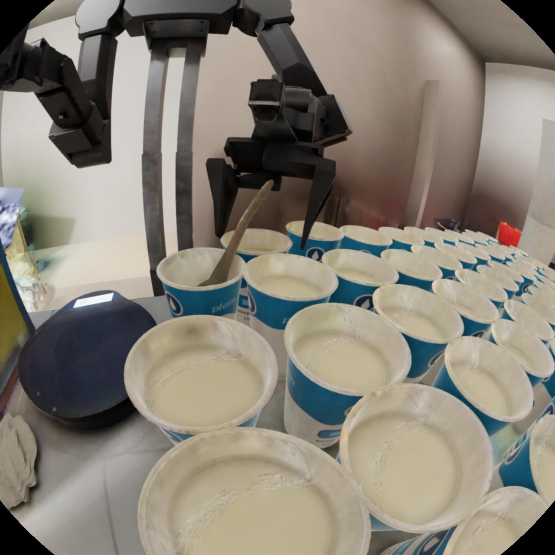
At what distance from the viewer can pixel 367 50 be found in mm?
1053

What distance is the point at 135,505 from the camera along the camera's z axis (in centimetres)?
8.7

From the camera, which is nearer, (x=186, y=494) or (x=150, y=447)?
(x=186, y=494)

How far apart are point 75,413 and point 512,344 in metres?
0.354

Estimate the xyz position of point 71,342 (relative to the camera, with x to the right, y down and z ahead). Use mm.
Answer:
(-180, 57, 156)

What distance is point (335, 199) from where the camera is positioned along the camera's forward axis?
5.056 feet

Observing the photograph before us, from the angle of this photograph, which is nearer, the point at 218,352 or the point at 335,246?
the point at 218,352

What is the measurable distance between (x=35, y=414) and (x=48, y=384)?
0.160ft

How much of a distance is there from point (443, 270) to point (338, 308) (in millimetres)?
177

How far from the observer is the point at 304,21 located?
0.850 m

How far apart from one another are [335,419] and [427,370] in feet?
0.279

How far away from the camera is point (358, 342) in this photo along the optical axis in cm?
15.3

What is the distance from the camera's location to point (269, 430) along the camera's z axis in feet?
0.249

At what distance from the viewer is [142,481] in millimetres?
103

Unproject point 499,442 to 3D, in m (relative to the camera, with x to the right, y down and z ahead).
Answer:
(0.209, 0.155, 0.124)

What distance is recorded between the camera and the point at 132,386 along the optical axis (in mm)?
83
